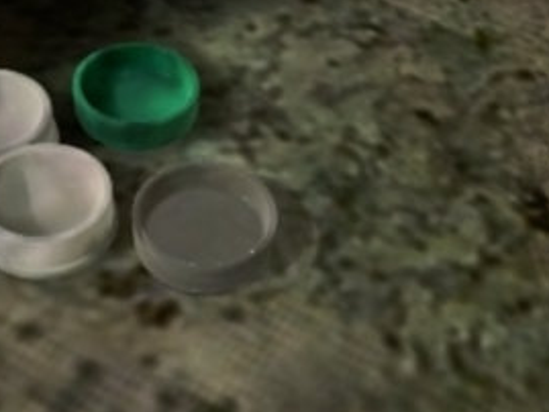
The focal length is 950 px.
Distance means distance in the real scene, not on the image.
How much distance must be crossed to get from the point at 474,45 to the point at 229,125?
86 millimetres

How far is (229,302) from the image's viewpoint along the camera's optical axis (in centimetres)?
22.3

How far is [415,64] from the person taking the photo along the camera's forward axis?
0.28m

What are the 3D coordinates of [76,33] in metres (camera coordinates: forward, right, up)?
(0.276, -0.056, 0.049)

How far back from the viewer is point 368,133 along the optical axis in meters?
0.26

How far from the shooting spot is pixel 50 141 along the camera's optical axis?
0.24 metres

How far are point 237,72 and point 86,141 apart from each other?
4.8cm

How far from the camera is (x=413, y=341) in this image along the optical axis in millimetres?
220

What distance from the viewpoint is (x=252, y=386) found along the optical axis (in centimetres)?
21.0

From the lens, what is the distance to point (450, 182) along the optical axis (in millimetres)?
253

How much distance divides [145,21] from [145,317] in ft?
0.33

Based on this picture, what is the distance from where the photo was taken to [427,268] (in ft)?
0.77

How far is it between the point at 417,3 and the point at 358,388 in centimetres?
14.2

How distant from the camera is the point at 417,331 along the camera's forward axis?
222mm

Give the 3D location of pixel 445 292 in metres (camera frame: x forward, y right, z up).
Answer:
(0.230, 0.042, -0.021)

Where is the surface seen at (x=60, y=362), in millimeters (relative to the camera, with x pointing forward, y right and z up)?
(210, -45, -33)

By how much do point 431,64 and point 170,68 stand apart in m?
0.08
